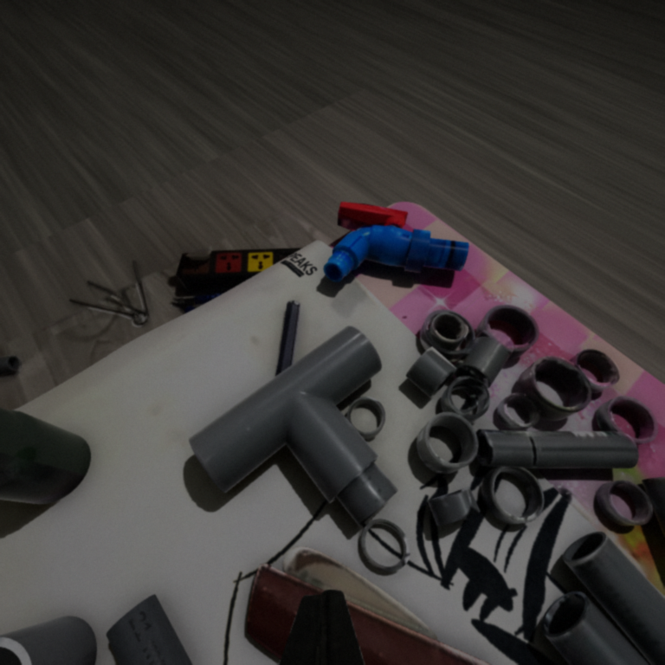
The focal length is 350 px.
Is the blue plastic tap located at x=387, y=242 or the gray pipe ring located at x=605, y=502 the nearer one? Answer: The gray pipe ring.
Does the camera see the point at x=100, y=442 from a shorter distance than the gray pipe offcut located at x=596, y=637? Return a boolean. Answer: False
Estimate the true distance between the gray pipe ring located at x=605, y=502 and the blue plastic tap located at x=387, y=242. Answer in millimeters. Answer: 201 mm.
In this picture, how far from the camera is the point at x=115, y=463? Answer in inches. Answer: 7.9 in.
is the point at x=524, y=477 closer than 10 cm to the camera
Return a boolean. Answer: False
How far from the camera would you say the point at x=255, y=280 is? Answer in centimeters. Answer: 27.1 cm.
